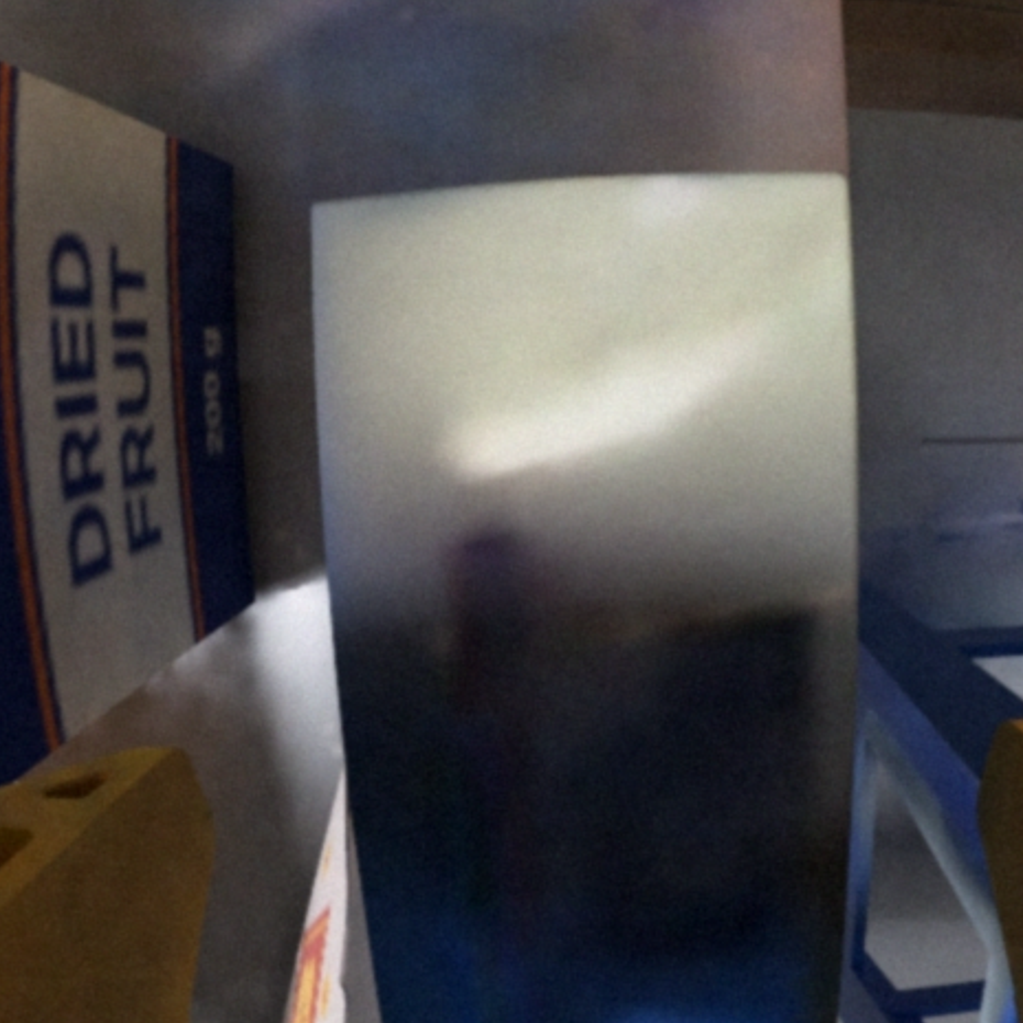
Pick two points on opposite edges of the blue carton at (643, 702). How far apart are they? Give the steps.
Actual size ≈ 4.8 cm
Opposite edges: (339, 713), (855, 695)
Size in the image = √((855 - 339)² + (713 - 695)²) = 516 px
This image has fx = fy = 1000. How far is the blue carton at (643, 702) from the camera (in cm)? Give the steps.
Depth = focal length · actual size / size in the image = 1000 · 4.8 / 516 = 9.3 cm
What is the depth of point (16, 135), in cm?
12.4
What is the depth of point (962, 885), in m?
0.512
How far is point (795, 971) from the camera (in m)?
0.096
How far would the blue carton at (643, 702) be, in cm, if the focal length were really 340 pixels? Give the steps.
Depth = focal length · actual size / size in the image = 340 · 4.8 / 516 = 3.2 cm
